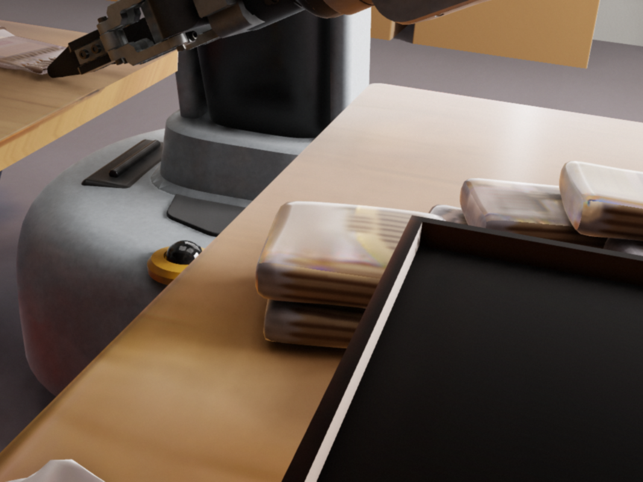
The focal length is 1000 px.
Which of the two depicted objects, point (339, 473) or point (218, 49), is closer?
point (339, 473)

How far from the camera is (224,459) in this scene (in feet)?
0.956

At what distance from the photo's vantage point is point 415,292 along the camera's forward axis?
0.210 metres

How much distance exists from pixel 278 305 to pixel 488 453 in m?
0.196

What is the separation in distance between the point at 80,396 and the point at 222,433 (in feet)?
0.157

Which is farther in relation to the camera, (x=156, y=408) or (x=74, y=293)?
(x=74, y=293)

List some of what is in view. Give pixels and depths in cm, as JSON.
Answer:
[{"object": "packet", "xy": [626, 200], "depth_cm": 38.0}]

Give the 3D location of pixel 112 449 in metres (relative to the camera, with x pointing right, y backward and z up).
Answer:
(-0.060, -0.291, -0.060)

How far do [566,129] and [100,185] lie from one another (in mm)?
672

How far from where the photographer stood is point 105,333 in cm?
102.9

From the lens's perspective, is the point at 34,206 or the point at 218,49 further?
the point at 34,206

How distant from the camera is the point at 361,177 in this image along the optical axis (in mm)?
524

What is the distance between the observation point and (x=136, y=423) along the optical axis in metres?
0.304

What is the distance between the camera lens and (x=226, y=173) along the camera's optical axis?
1.134 m

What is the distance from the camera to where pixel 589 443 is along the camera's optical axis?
16.4 centimetres

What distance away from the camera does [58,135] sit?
581 millimetres

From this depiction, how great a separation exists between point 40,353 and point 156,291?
201mm

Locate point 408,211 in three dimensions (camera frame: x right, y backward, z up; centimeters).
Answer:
(3.4, -39.4, 1.2)
